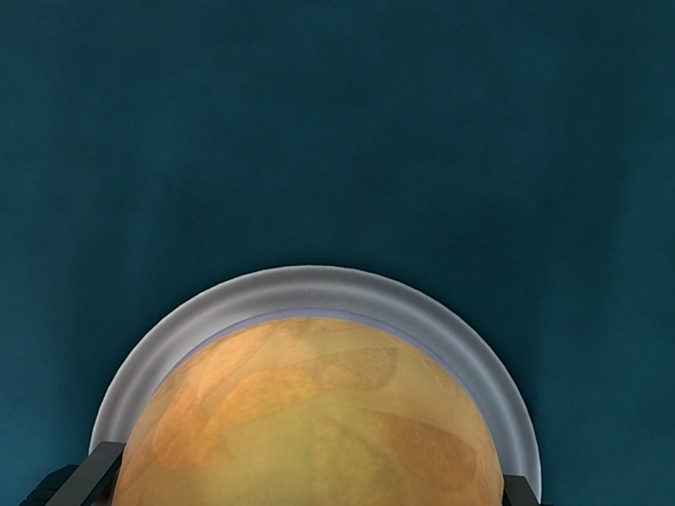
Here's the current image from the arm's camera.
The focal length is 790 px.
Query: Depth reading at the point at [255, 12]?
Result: 149 mm
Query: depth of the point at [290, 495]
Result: 108 mm
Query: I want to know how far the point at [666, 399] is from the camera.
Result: 157 mm
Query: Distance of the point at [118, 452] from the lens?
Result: 143 mm
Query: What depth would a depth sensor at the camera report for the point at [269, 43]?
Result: 150 mm
